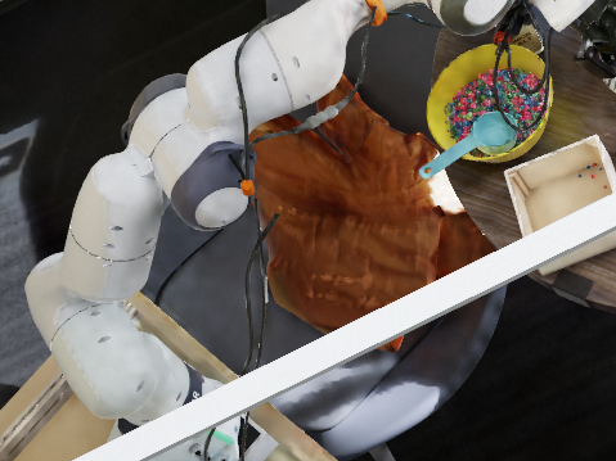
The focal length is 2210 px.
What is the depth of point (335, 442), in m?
3.54
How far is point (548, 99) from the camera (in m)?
2.90
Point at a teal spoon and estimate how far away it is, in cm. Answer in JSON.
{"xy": [495, 135], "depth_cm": 291.4}
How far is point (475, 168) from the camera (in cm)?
293.6
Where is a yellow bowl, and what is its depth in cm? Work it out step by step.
Position in the image: (488, 58)
Opposite edges: (432, 137), (479, 46)
Size in the image = √((479 − 432)² + (137 − 46)²) = 102 px
Physical size ≈ 14.3 cm
Distance from the camera = focal length × physical size ÷ size in the image = 2210 × 14.3 ÷ 102 = 309.8 cm
